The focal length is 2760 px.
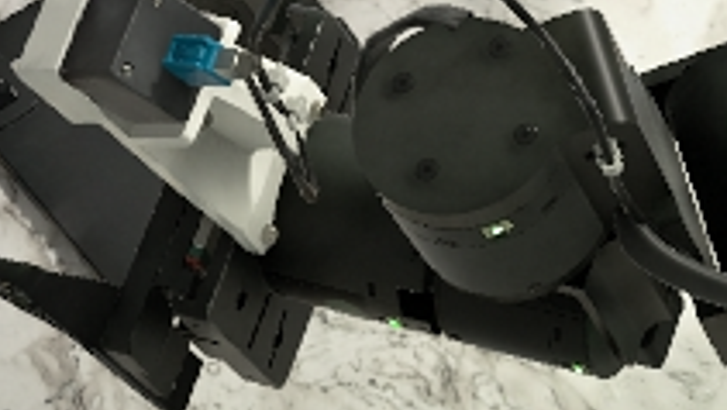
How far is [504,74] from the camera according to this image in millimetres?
708

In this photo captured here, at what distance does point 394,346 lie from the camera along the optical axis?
109.8cm

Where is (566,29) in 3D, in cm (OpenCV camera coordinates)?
(5.2, -4.5, 70.8)

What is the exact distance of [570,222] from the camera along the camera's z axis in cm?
72.1

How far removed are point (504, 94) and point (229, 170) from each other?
10.8 cm

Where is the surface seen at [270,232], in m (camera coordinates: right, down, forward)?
(-0.027, 0.008, 0.790)

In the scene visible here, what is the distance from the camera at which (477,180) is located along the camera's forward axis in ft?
2.29

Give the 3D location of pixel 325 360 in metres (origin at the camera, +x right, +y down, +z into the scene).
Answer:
(-0.015, 0.061, 1.094)

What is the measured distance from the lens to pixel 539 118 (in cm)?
69.9

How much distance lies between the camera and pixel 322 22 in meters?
0.81

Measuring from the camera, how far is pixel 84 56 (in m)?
0.74

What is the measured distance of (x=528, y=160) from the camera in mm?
695

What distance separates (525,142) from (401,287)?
100 millimetres

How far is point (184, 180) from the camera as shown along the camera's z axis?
0.77 metres
